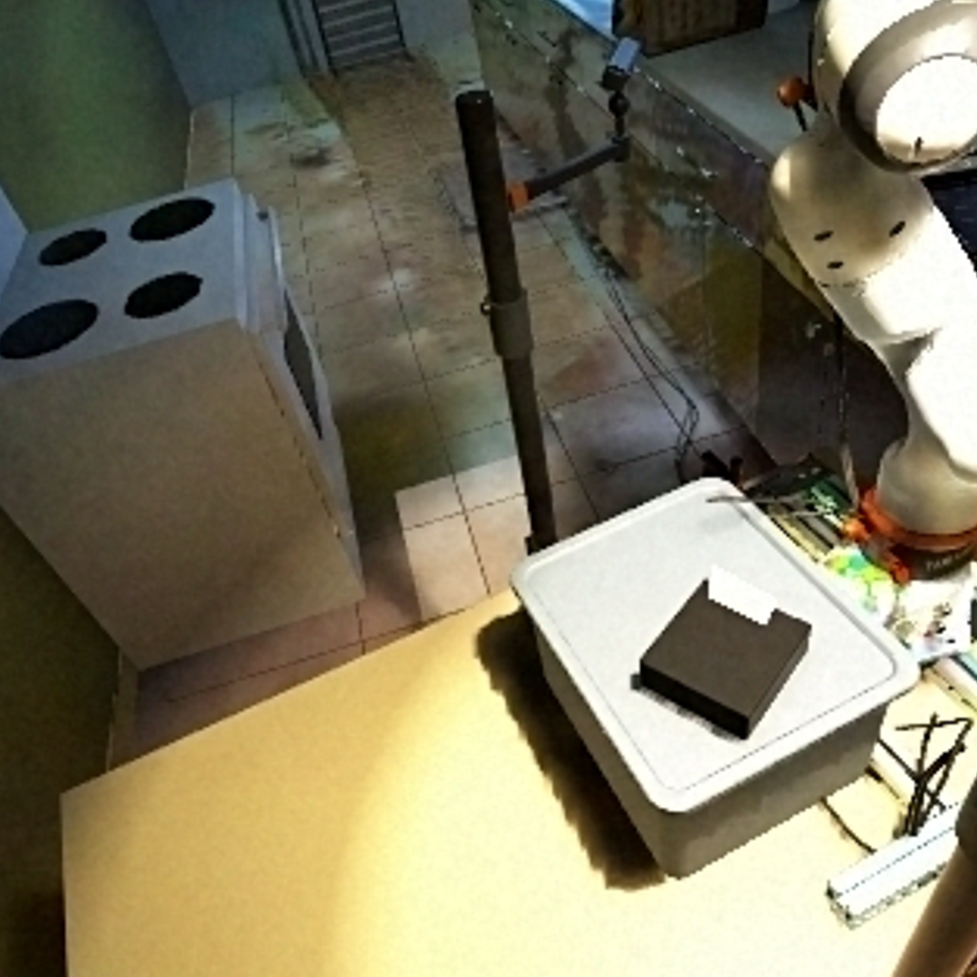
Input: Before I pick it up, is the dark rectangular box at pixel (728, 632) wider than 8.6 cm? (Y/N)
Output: Y.
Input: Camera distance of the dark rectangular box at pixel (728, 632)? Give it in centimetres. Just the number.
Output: 80.6
